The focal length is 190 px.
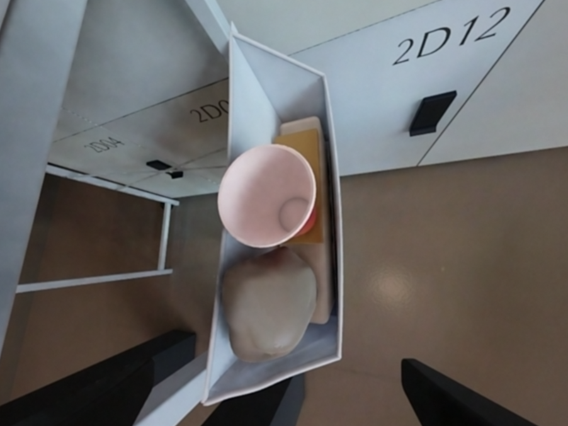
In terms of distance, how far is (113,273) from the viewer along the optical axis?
1111mm

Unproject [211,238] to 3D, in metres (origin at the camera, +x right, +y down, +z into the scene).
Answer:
(-0.362, 0.128, 0.923)

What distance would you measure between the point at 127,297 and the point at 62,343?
62.0cm

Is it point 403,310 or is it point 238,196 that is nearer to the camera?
point 238,196

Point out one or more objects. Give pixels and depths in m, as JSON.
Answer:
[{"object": "cup", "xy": [278, 179], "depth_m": 0.231}]

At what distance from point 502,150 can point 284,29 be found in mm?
716

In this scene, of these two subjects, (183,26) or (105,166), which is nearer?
(183,26)

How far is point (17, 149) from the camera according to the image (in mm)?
72

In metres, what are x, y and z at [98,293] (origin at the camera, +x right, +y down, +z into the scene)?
(-1.127, 0.493, 1.120)

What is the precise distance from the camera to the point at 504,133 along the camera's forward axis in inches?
19.27

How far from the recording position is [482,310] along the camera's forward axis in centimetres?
56.0

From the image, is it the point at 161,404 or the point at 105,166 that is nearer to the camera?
the point at 161,404

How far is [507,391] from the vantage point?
514 mm

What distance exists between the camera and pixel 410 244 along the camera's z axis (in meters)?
0.650

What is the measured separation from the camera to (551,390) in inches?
19.32

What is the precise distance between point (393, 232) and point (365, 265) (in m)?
0.153

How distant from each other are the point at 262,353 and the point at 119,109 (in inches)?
20.16

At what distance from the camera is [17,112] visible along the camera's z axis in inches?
2.85
